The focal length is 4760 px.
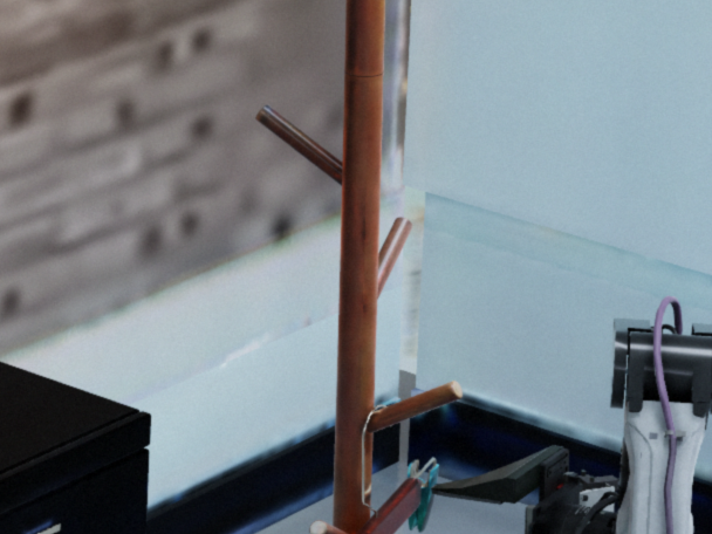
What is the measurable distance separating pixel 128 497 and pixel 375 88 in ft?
4.186

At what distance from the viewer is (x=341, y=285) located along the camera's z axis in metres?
3.991

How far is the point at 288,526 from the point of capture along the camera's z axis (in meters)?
6.035

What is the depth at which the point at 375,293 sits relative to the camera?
3.992 metres

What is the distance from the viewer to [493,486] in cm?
405.1

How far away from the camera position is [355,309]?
398.9cm

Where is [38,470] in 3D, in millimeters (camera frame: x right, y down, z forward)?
(-332, 212, 4968)

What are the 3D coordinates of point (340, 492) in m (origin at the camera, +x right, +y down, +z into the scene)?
(-0.013, 0.192, 4.049)

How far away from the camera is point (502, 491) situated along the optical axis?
404.8 centimetres

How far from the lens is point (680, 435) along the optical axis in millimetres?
3746

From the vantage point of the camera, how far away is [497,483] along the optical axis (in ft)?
13.282

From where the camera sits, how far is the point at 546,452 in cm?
410.6

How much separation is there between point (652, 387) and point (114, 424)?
139.4cm

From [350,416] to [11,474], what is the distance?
38.88 inches

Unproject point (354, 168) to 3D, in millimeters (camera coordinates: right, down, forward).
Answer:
(-1, -82, 3948)

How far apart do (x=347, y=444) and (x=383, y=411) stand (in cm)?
4.3
